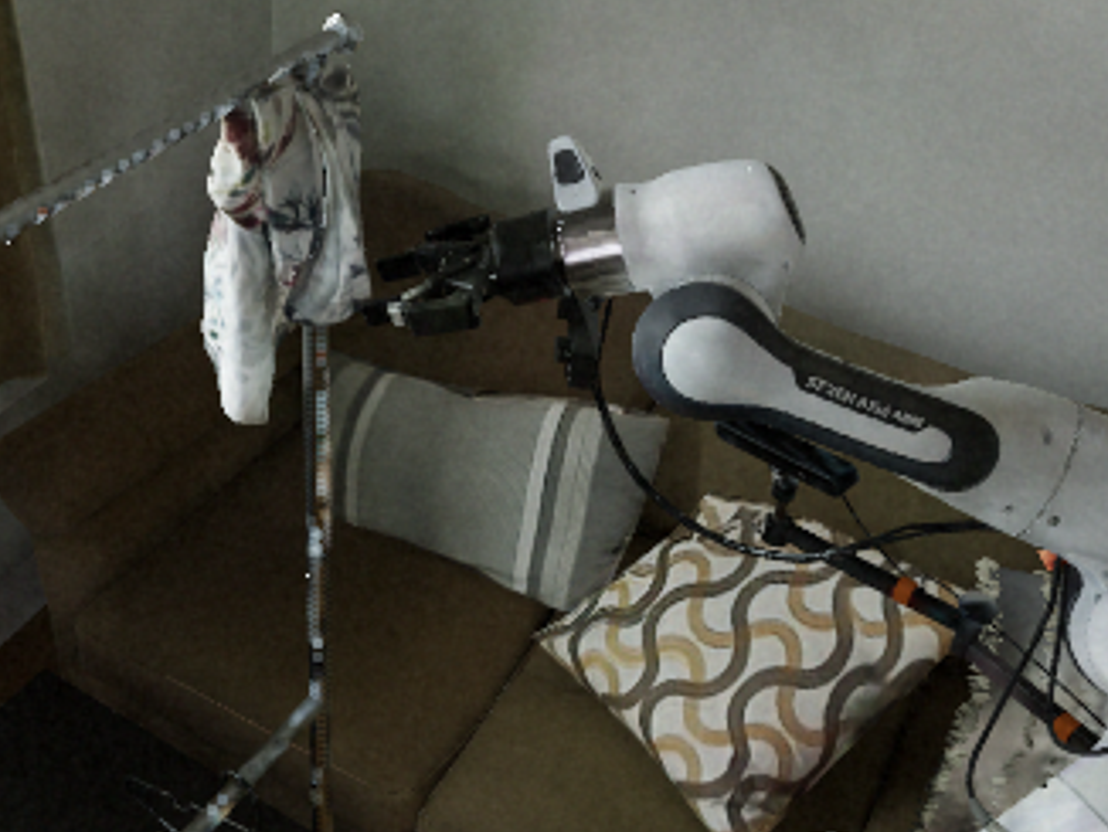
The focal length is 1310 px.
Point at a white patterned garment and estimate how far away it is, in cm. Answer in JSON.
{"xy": [273, 154], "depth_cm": 101.7}
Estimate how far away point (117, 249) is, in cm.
256.2
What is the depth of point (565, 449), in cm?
219.6
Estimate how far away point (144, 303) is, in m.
2.71
